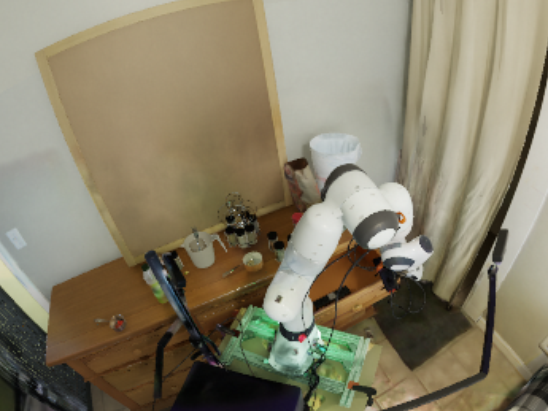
> Need depth of the wooden furniture near 119,378 from the camera.
1.30 m
> Need the farther of the surface at 26,308 and the surface at 164,319 from the camera.
the surface at 26,308
> The white plastic measuring jug near 197,259 — depth?
1.31 m
